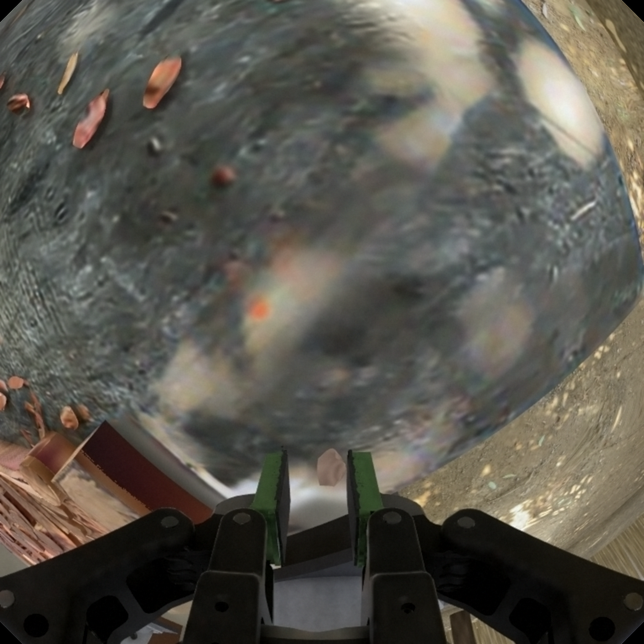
- farther of the wood chip near (80, 136) and pixel (93, 527): Pixel (93, 527).
- farther of pixel (297, 568) and pixel (132, 496): Pixel (297, 568).
- farther of pixel (127, 495) and pixel (459, 545): Pixel (127, 495).
- farther of pixel (66, 448) and pixel (34, 461): Pixel (66, 448).
